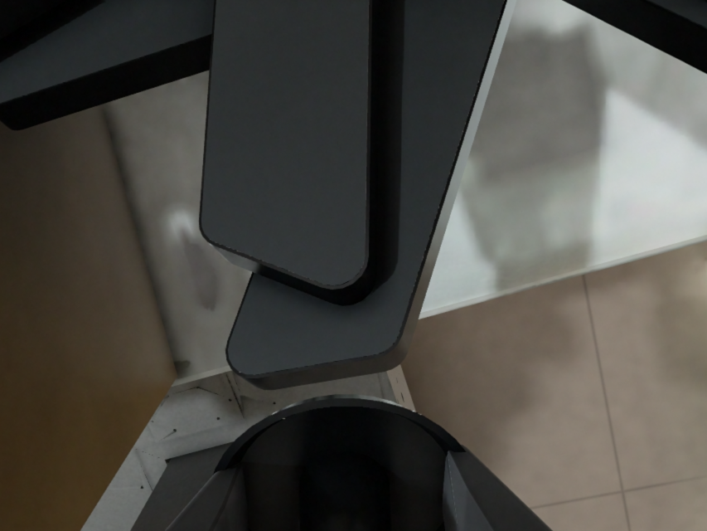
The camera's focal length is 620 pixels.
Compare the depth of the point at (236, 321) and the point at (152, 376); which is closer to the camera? The point at (236, 321)
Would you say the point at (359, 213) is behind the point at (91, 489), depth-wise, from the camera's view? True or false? False
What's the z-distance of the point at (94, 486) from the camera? 19.8 cm
